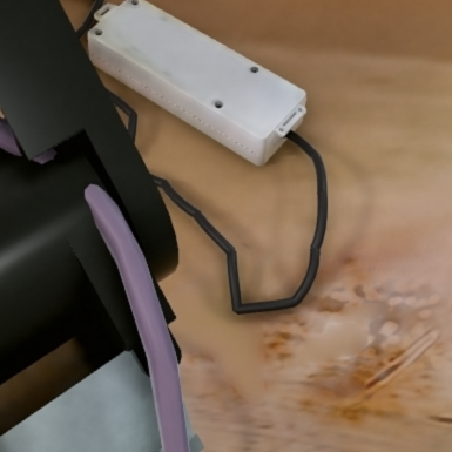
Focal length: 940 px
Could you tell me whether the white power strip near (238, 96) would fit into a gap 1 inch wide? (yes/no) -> no
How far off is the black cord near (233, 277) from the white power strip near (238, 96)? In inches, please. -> 5.1 inches
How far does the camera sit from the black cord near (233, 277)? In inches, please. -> I'd estimate 22.0 inches.
